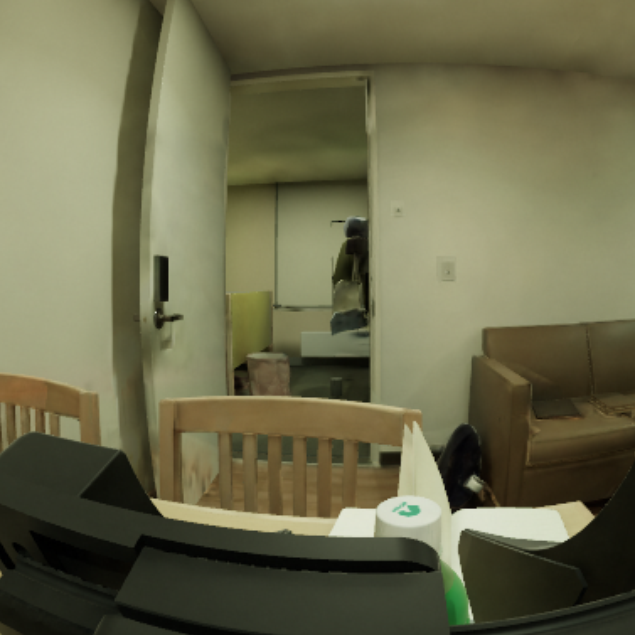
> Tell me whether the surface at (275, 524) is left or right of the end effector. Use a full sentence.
With respect to the fingers, the surface at (275, 524) is located on the left.
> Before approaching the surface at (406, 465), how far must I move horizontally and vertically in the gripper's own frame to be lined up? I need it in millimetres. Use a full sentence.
Move the gripper 35 millimetres to the right and 147 millimetres down.
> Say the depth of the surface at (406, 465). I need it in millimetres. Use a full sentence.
The camera is separated from the surface at (406, 465) by 384 millimetres.
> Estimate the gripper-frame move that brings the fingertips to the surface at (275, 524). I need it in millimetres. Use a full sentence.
Move 117 millimetres to the left, 306 millimetres down and 278 millimetres forward.
